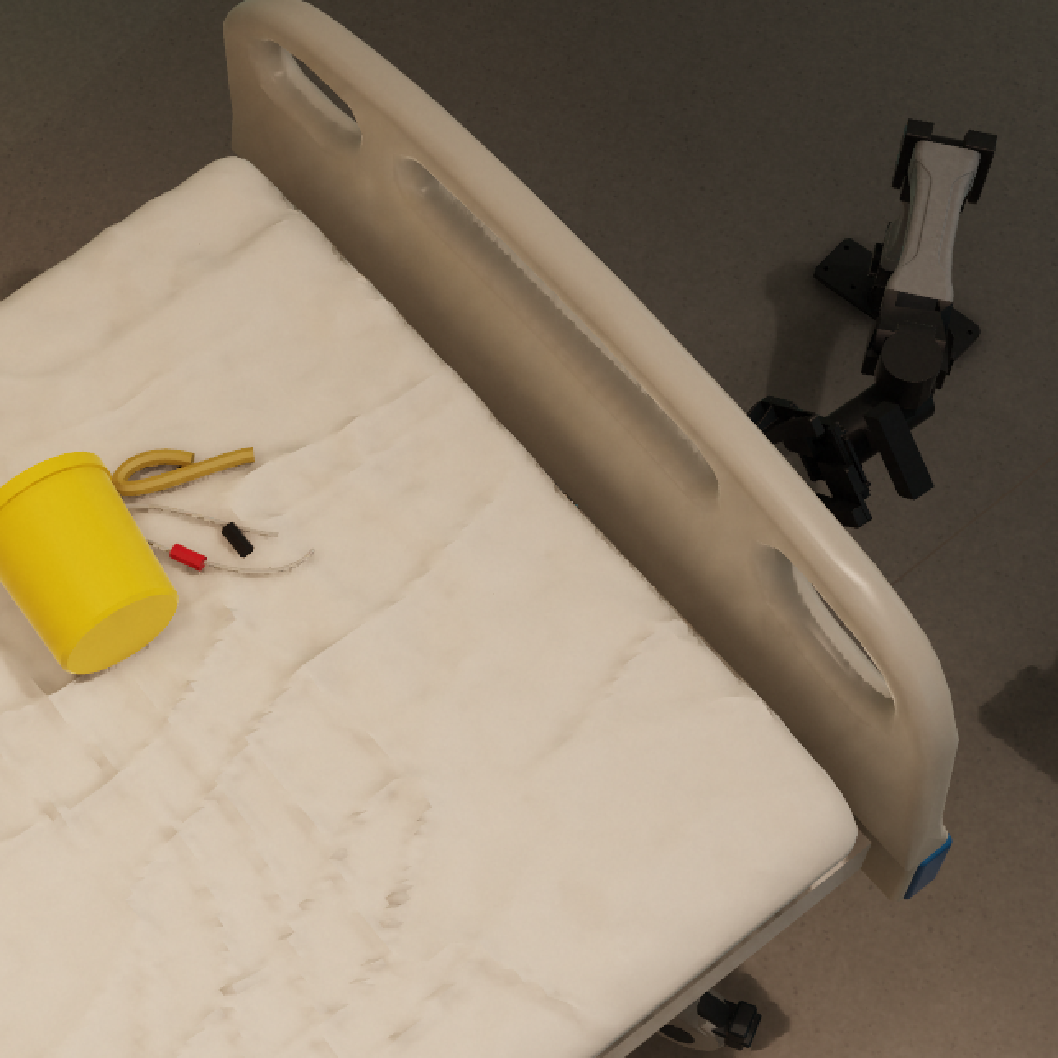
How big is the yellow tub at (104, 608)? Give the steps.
Physical size ≈ 17.6 cm
Edge pixels: (17, 474), (135, 651)
Size in the image = sqrt((135 - 17)^2 + (651 - 474)^2) = 213 px
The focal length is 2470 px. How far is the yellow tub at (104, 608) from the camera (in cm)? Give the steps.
Depth = focal length * physical size / size in the image = 2470 * 17.6 / 213 = 204.1 cm
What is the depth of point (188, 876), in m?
1.948
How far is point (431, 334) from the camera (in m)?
2.288
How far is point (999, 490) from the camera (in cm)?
281.1
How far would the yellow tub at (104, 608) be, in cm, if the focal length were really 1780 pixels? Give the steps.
Depth = focal length * physical size / size in the image = 1780 * 17.6 / 213 = 147.1 cm
